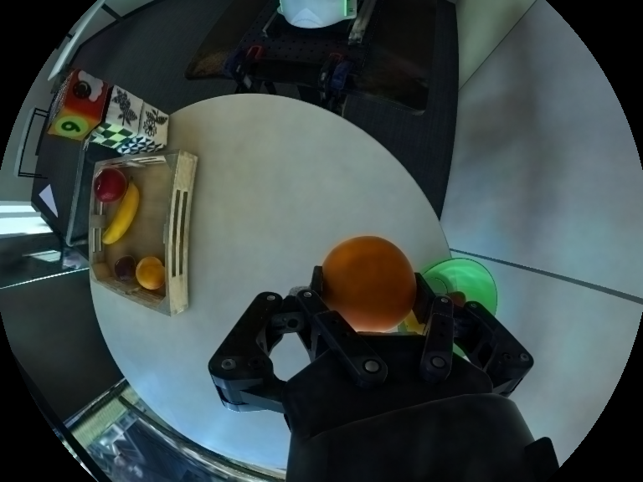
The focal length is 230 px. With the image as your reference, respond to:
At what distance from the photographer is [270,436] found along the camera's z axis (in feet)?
1.26

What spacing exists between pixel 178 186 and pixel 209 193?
57mm

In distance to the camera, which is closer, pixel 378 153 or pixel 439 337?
pixel 439 337

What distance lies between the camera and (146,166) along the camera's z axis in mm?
352

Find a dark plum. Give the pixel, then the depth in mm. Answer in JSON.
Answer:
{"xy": [121, 268], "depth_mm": 324}

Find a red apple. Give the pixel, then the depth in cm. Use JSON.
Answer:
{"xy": [109, 182], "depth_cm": 29.7}

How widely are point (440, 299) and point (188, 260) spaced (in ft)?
1.30

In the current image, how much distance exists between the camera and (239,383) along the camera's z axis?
64mm

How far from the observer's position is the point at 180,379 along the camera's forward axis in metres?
0.39

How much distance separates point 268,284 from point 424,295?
270 millimetres

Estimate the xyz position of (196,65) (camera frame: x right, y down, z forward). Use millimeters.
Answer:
(-324, -454, 399)

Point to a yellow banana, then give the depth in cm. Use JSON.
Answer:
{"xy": [126, 204], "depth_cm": 32.5}

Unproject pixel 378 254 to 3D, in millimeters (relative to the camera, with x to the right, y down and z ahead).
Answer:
(35, 8, 134)

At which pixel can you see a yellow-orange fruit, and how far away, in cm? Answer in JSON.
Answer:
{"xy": [146, 277], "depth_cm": 30.9}

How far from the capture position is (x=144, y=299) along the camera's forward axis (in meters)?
0.34

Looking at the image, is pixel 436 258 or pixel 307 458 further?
pixel 436 258

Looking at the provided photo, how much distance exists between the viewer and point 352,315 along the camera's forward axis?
0.418 ft

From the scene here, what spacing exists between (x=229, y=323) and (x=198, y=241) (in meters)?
0.15

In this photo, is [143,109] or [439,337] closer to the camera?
[439,337]

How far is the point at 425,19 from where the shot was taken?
1.138 feet

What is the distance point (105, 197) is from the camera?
30.3 centimetres

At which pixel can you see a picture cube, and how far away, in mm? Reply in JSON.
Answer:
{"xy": [98, 115], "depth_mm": 178}
